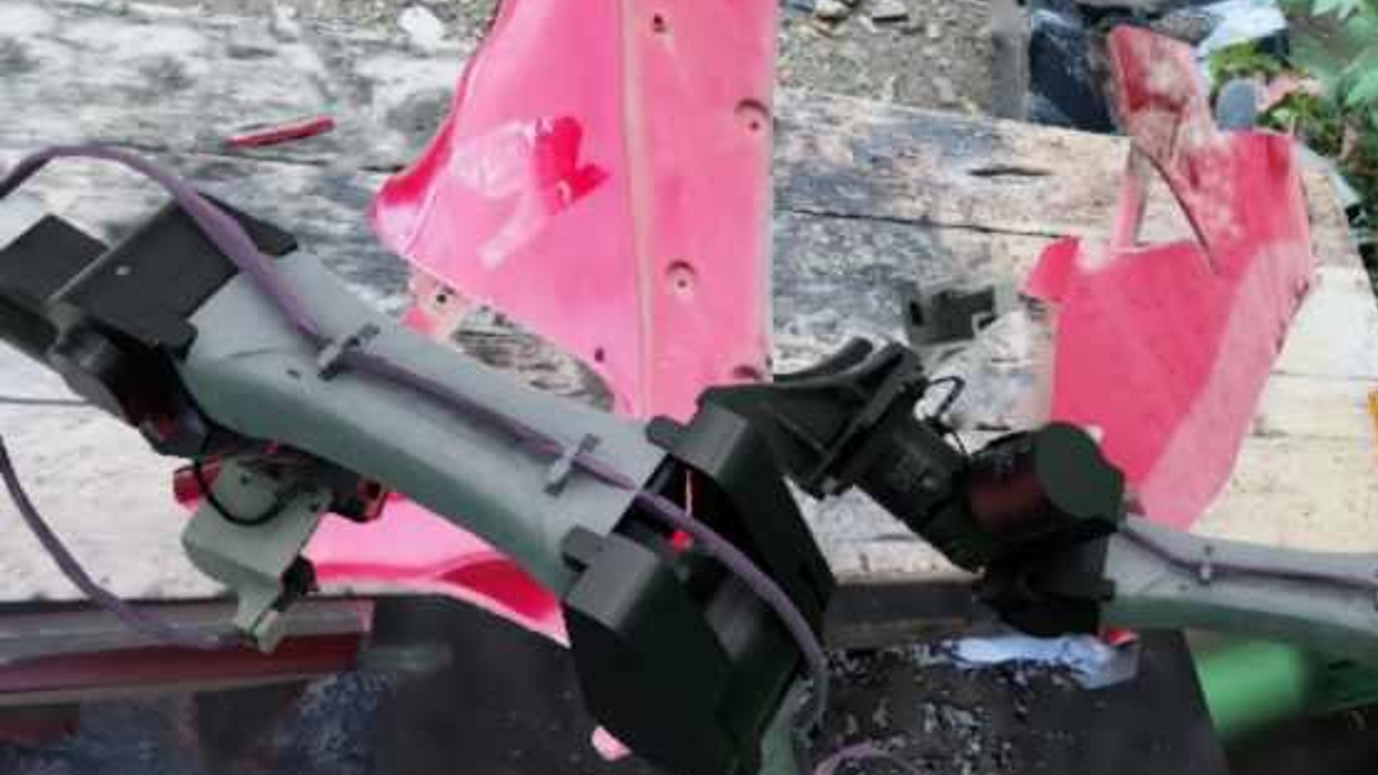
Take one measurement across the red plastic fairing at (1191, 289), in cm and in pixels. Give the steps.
Physical span ≈ 24.4 cm
Edge pixels: (1051, 243), (1291, 322)
Apparent span = √((1291 − 1051)² + (322 − 243)²) = 253 px
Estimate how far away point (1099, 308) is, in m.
1.011
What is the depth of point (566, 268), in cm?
67.3
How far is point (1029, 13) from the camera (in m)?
2.047
